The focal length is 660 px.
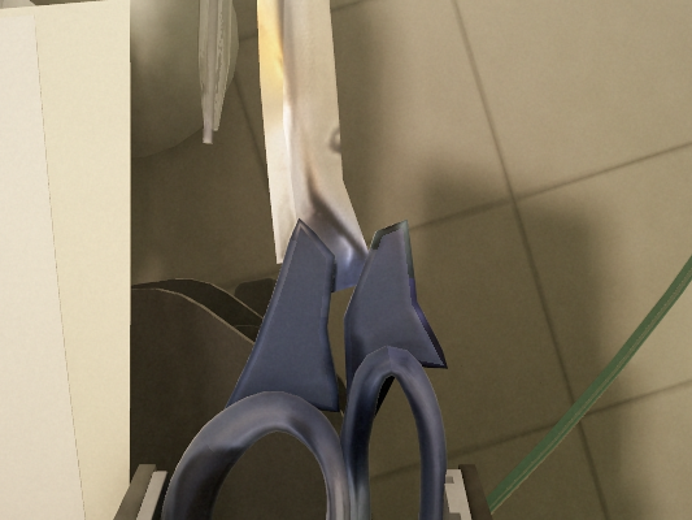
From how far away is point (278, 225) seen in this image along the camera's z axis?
0.149 meters

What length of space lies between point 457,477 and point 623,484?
0.890m

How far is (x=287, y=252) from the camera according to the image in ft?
0.469

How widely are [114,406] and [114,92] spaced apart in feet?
0.249

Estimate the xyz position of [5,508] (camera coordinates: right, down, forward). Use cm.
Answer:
(-8.3, 6.1, 16.2)

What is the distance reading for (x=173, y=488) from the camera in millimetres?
135

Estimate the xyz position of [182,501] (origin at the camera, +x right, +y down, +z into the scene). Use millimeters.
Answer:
(-33, 48, 133)

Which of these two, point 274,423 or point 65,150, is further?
point 65,150

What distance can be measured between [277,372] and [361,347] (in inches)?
0.75

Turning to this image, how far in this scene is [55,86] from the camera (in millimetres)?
159

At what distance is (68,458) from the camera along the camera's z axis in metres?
0.162

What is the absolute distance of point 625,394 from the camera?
908 mm

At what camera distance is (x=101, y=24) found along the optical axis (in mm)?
158

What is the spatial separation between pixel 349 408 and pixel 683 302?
2.925 feet

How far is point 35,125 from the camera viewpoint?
15.8cm

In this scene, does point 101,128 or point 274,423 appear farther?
point 101,128

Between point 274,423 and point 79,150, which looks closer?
point 274,423
